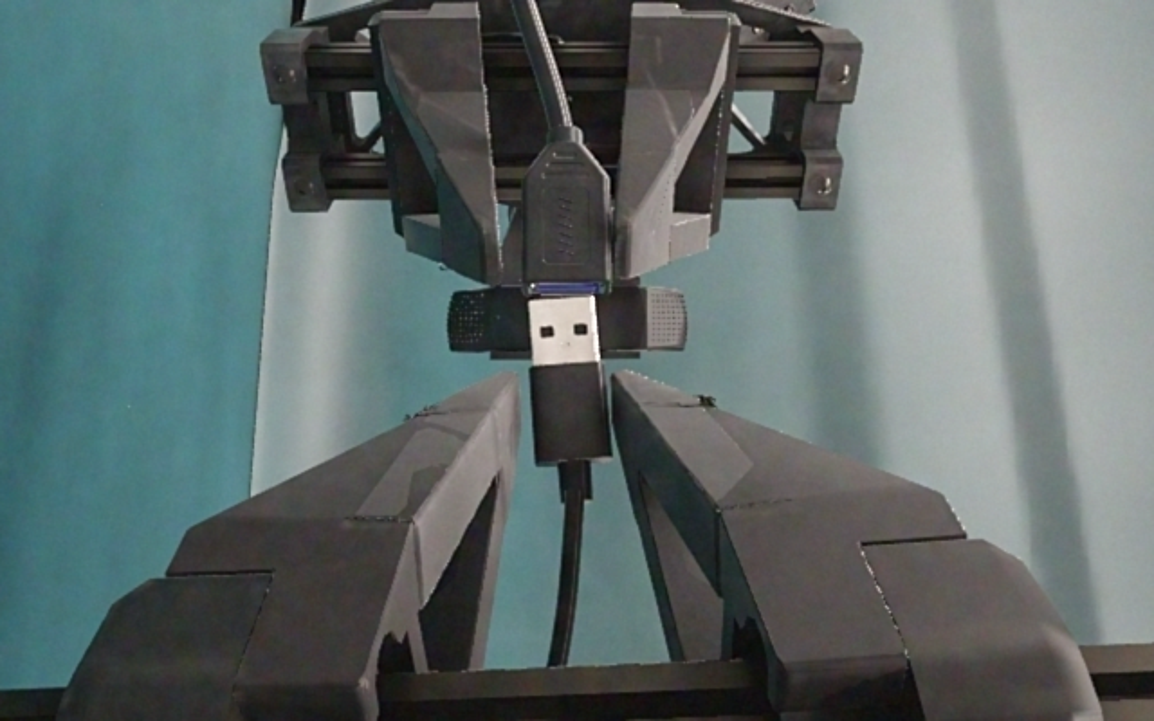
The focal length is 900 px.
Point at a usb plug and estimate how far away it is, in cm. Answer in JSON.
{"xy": [572, 424], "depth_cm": 16.0}
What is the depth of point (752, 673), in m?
0.09
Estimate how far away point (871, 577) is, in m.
0.08
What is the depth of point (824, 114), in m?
0.24
